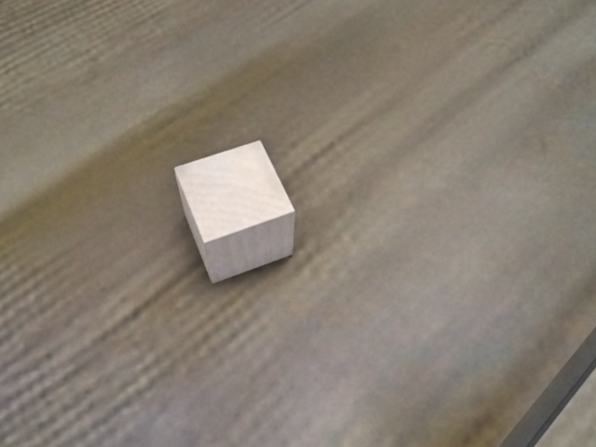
lens-to-light wooden cube at pixel <248, 193> distance (centimetres) ... 18.9
which farther the surface at <442, 16> or the surface at <200, 357> ... surface at <442, 16>
which farther the surface at <190, 56> or the surface at <539, 231> ... surface at <190, 56>
the light wooden cube at pixel <248, 193>–the surface at <539, 231> distance (centimetres) ... 10.8
camera-to-surface at <146, 213> distance (centimetres) ... 21.9
the surface at <146, 213>–the surface at <130, 277> distance (centimetres) ... 2.5
